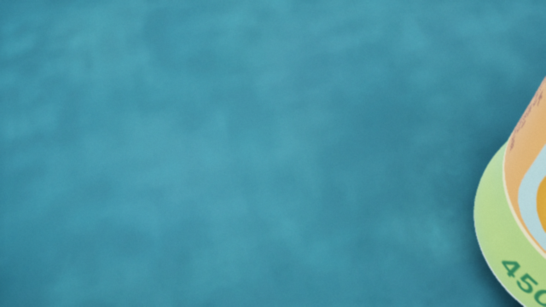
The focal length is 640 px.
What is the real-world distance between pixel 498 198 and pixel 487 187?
0.010m

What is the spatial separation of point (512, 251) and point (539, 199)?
2.5 centimetres

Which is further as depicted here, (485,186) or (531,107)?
(485,186)

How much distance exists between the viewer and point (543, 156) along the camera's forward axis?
0.140 m

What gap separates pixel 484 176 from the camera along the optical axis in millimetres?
186

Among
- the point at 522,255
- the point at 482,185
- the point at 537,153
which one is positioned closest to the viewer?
the point at 537,153

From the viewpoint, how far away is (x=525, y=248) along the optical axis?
16.1 cm

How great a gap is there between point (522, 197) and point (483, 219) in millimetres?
26

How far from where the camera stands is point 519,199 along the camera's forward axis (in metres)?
0.156

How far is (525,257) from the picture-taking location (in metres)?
0.163

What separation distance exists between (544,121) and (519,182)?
0.84 inches

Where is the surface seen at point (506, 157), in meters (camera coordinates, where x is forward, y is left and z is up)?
(0.166, -0.061, -0.001)

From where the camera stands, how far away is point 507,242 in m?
0.168

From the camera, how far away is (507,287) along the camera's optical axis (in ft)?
0.586

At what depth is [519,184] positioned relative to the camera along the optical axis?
155 millimetres

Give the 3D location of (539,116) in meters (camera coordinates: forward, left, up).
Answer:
(0.142, -0.059, 0.008)

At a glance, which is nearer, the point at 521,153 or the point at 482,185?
the point at 521,153

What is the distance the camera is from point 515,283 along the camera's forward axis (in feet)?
0.564

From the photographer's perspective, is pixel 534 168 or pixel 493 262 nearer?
pixel 534 168

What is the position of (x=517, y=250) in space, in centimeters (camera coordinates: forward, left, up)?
(16.5, -6.3, -2.5)

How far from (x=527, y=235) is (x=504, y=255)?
1.5cm

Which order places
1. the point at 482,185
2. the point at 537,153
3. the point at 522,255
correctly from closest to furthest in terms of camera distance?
the point at 537,153, the point at 522,255, the point at 482,185

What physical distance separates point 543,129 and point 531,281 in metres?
0.048
